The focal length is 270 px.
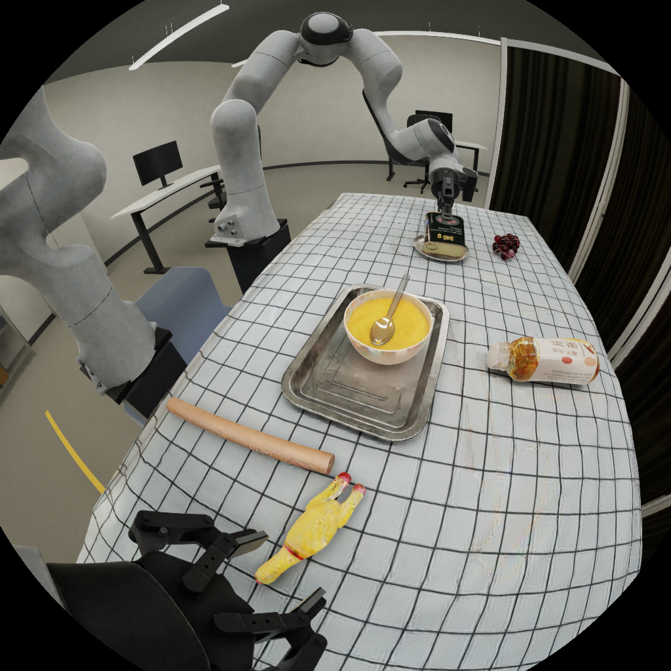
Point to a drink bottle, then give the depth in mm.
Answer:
(585, 362), 247 mm

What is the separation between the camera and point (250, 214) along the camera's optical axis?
2.055ft

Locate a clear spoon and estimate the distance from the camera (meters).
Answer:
(378, 329), 0.344 meters

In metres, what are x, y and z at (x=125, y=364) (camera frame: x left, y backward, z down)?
(0.353, -0.347, 0.049)

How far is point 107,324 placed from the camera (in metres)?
0.31

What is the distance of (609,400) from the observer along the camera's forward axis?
25.0 centimetres

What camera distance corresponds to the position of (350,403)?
1.051 feet

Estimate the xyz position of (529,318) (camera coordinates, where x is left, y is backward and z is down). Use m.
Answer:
(-0.353, -0.393, -0.030)

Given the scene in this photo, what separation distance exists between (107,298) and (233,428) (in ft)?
0.95

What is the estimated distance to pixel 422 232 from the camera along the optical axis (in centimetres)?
63.5

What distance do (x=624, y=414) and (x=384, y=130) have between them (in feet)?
2.69

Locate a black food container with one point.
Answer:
(450,244)

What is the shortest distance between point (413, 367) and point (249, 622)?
331 mm

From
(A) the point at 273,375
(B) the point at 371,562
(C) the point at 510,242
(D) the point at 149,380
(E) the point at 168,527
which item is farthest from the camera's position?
(C) the point at 510,242

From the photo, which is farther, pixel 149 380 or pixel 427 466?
pixel 149 380

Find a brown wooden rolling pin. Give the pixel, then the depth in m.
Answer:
(207, 420), 0.292 m

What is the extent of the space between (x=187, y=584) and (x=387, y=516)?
0.20 metres

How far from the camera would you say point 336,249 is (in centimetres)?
59.5

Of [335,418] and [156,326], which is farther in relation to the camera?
[156,326]

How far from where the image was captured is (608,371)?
28.6cm

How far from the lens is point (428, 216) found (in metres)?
0.53

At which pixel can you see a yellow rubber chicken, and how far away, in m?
(323, 512), 0.209 m
